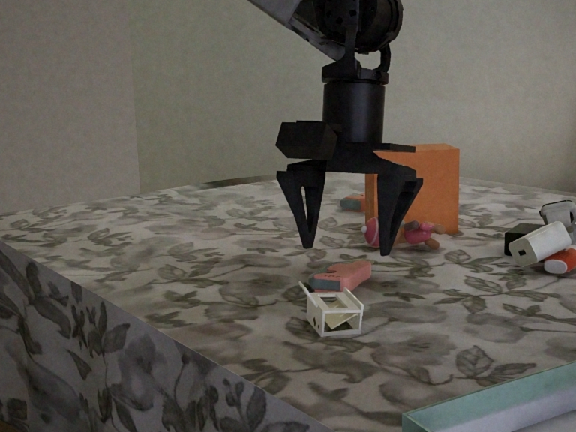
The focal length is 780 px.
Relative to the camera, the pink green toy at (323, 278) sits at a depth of 70.0 centimeters.
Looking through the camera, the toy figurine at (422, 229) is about 83.5 centimeters away.
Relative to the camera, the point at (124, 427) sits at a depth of 68.9 centimeters.
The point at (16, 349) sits 96.2 centimeters from the camera.
